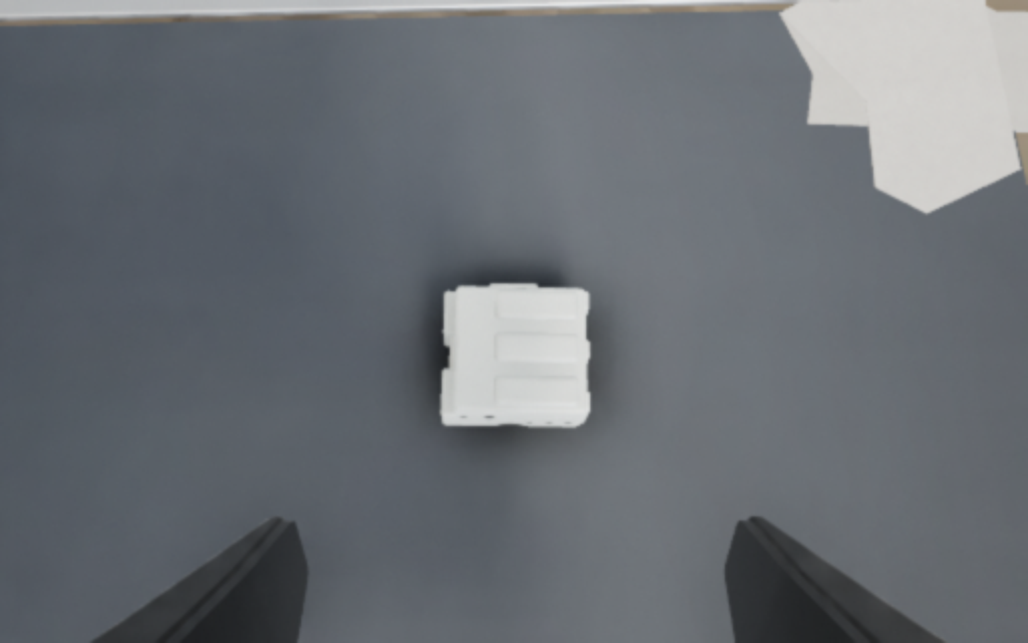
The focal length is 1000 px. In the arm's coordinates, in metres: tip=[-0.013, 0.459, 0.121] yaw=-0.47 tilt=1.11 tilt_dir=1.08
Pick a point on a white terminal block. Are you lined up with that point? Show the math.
White terminal block: pixel (519, 330)
Going straight down, the gripper lands at: (503, 574)
Error right in the picture ≈ 0.003 m
Error up in the picture ≈ 0.041 m
Picture right, in the arm's axes = (cos(yaw), sin(yaw)) = (cos(-0.47), sin(-0.47)) = (0.892, -0.453)
Picture up, in the arm's axes = (-sin(yaw), cos(yaw)) = (0.453, 0.892)
Move = error right × picture right + error up × picture up = 0.003 × (0.892, -0.453) + 0.041 × (0.453, 0.892) = (0.021, 0.035) m
New position = tip + move = (-0.013, 0.459) + (0.021, 0.035) = (0.008, 0.494) m
Distance to move = √(0.021² + 0.035²) = 0.041 m
Lined up (within 0.02 m)? 0.041 ≥ 0.02, so no
